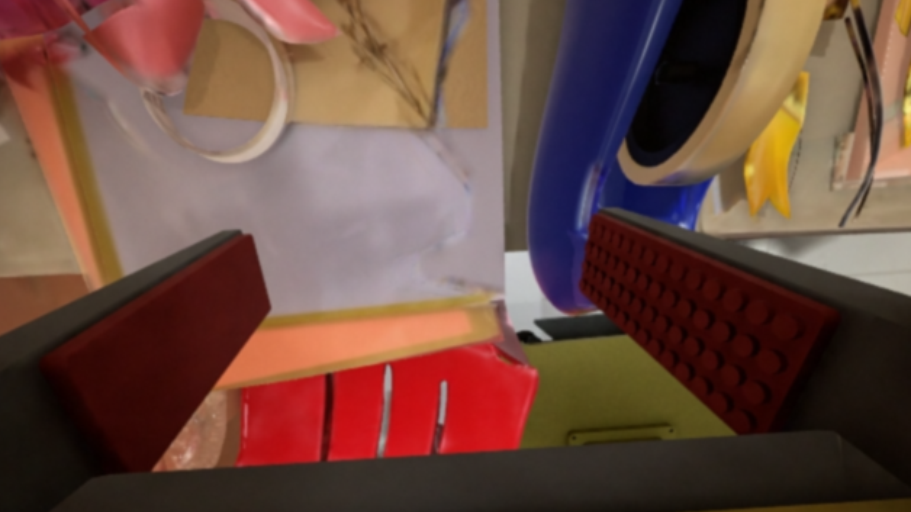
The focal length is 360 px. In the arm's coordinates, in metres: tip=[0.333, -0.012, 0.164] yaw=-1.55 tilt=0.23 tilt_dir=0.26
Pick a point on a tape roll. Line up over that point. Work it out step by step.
Tape roll: at (263, 141)
Where the gripper would land: (424, 232)
Error right in the picture ≈ -0.092 m
Error up in the picture ≈ 0.058 m
Picture right, in the arm's axes = (cos(yaw), sin(yaw)) = (cos(-1.55), sin(-1.55)) = (0.021, -1.000)
Picture up, in the arm's axes = (-sin(yaw), cos(yaw)) = (1.000, 0.021)
Move = error right · picture right + error up · picture up = -0.092 · (0.021, -1.000) + 0.058 · (1.000, 0.021) = (0.056, 0.093) m
Target = tip + move = (0.333, -0.012) + (0.056, 0.093) = (0.389, 0.081) m
Length of the move = √(0.056² + 0.093²) = 0.109 m
Lined up before the move (within 0.02 m)? 0.109 ≥ 0.02, so no
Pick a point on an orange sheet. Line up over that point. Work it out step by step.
Orange sheet: at (385, 335)
Where the gripper would land: (424, 232)
Error right in the picture ≈ -0.033 m
Error up in the picture ≈ -0.072 m
Picture right, in the arm's axes = (cos(yaw), sin(yaw)) = (cos(-1.55), sin(-1.55)) = (0.021, -1.000)
Picture up, in the arm's axes = (-sin(yaw), cos(yaw)) = (1.000, 0.021)
Move = error right · picture right + error up · picture up = -0.033 · (0.021, -1.000) + (-0.072) · (1.000, 0.021) = (-0.073, 0.031) m
Target = tip + move = (0.333, -0.012) + (-0.073, 0.031) = (0.260, 0.019) m
Length of the move = √((-0.073)² + 0.031²) = 0.079 m
Lined up before the move (within 0.02 m)? 0.079 ≥ 0.02, so no
